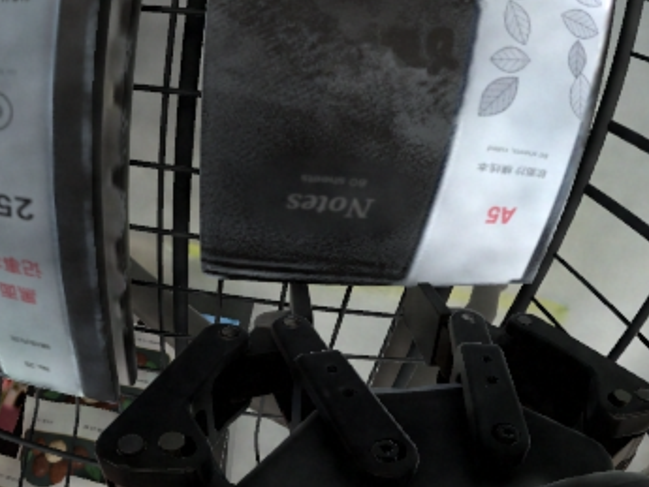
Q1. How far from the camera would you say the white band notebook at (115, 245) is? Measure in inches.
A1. roughly 5.4 in

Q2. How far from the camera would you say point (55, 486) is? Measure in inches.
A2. roughly 10.5 in

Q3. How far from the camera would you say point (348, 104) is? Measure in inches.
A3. roughly 4.6 in

